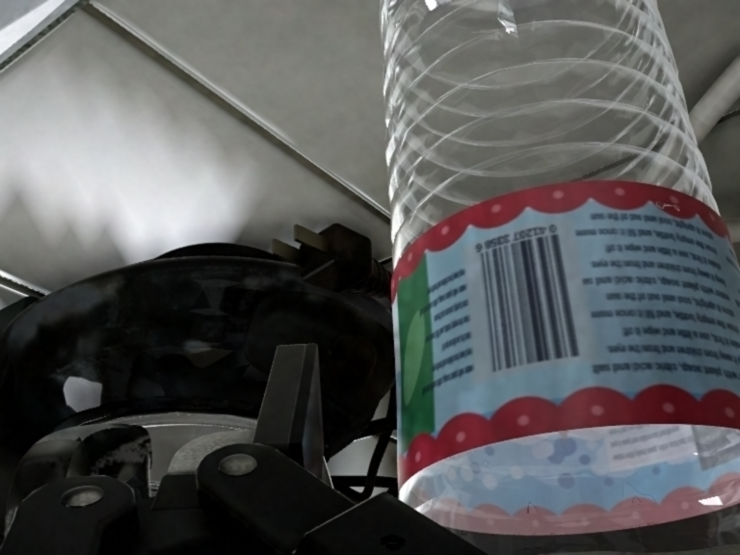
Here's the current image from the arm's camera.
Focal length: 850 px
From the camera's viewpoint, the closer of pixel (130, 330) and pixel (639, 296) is pixel (639, 296).
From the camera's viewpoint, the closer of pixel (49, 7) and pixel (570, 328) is pixel (570, 328).
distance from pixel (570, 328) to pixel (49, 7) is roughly 16.8 cm
